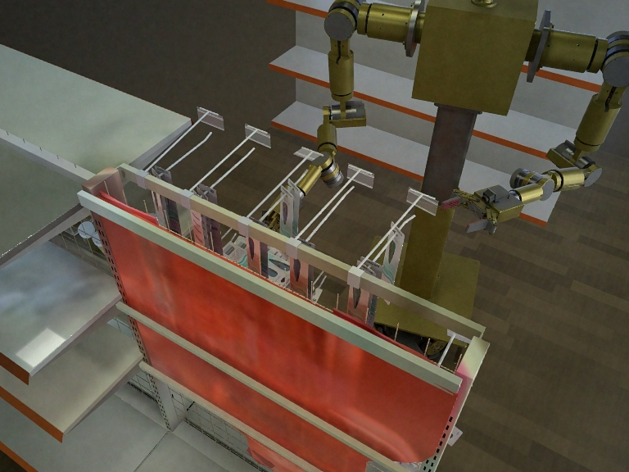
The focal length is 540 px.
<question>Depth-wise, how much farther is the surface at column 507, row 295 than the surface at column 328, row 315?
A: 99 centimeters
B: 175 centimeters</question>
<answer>B</answer>
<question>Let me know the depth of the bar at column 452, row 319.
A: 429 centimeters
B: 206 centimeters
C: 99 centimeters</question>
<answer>C</answer>
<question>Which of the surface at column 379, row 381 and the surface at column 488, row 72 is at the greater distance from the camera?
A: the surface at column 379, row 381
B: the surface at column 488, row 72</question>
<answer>B</answer>
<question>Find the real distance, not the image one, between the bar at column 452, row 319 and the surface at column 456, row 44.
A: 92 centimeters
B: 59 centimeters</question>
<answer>A</answer>
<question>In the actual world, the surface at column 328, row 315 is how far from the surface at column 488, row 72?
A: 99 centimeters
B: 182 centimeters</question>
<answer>A</answer>
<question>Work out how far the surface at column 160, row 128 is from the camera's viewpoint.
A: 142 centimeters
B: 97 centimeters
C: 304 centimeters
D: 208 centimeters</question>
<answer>A</answer>
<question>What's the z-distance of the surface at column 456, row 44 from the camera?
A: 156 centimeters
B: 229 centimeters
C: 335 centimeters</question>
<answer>A</answer>
